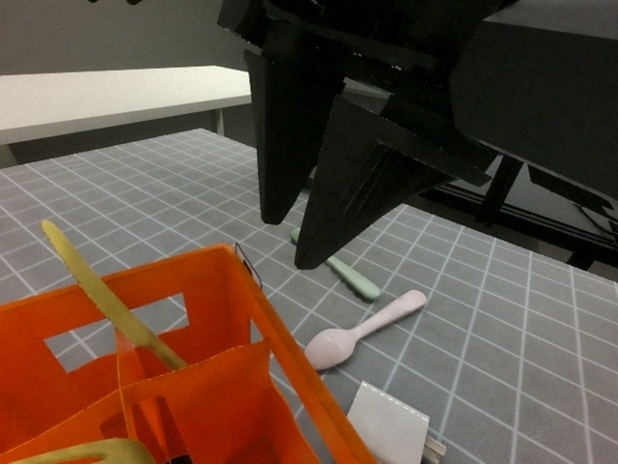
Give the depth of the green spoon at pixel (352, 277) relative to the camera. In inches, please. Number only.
13.8

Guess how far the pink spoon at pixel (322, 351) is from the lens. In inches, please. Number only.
10.3

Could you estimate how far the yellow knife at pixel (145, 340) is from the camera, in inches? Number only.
6.2

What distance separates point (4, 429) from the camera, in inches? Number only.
5.9

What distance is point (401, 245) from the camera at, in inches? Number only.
16.7

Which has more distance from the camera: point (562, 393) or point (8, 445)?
point (562, 393)

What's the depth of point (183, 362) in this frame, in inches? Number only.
7.4

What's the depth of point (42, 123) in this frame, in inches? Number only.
26.5

